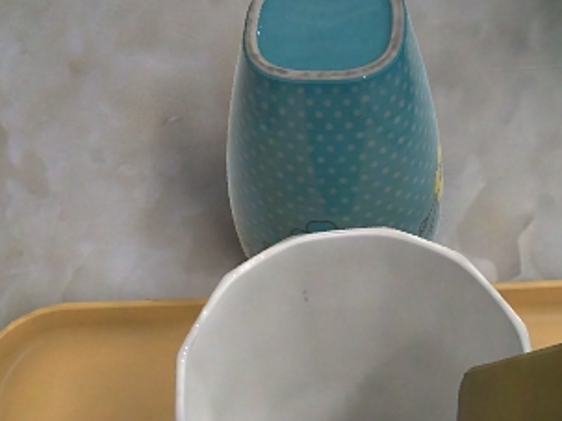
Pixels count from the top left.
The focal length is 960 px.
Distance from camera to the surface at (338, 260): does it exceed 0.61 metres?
no
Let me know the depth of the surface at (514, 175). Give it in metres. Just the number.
0.394
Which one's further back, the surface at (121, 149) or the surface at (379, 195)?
surface at (121, 149)
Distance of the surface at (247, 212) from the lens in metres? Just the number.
0.345
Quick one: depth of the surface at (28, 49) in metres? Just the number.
0.464
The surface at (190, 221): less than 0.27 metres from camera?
no
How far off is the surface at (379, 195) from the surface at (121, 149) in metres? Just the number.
0.144
